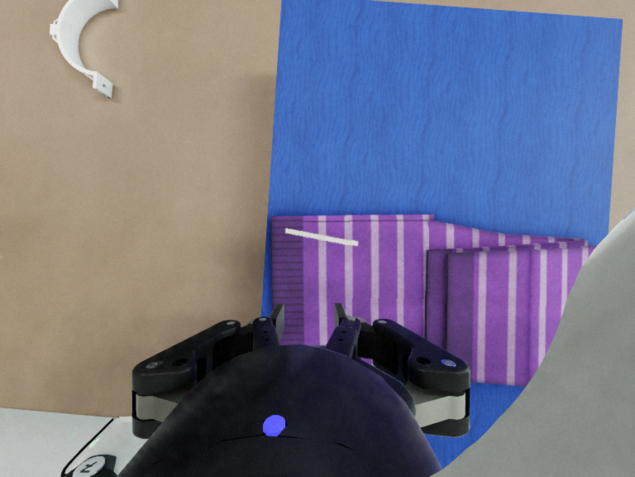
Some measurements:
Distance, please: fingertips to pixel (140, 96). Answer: I estimate 15.6in.
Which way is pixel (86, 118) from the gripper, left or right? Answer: Left.
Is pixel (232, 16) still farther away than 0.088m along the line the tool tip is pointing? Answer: Yes
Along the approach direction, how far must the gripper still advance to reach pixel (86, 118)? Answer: 5.7in along the approach axis.
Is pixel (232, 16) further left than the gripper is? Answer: Yes
